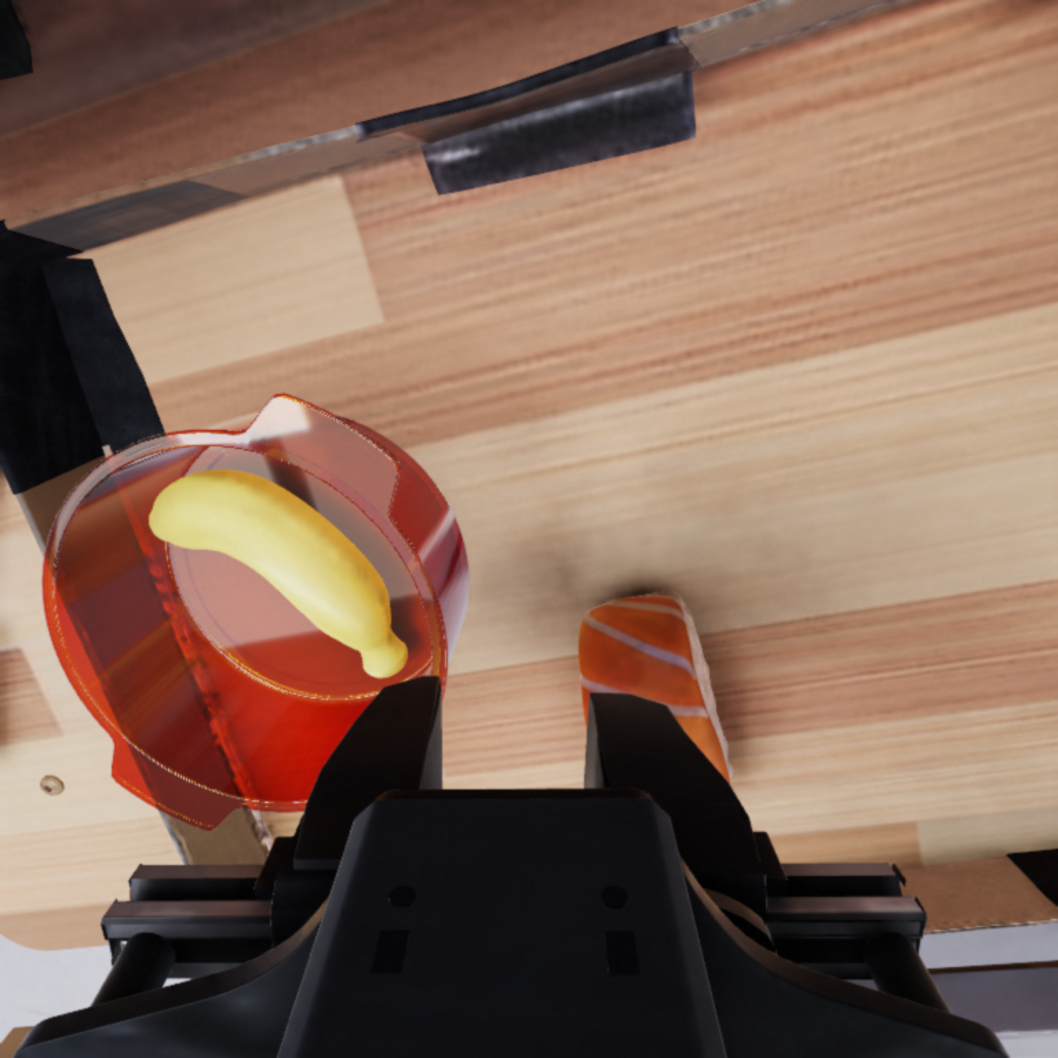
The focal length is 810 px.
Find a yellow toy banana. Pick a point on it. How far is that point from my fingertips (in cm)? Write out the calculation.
Where the fingertips would meet: pixel (521, 740), depth: about 14.5 cm
Yellow toy banana: pixel (349, 610), depth: about 17.9 cm
Ahead = object depth - fingertip depth = 17.9 - 14.5 = 3.4 cm
Right of the fingertips: about -3.8 cm
Down from the fingertips: about -2.0 cm
Straight-line distance = sqrt(ahead^2 + right^2 + down^2) = sqrt(3.4^2 + (-3.8)^2 + (-2.0)^2) = 5.5 cm
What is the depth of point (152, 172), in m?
0.173
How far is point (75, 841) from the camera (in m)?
0.245
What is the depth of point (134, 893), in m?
0.105
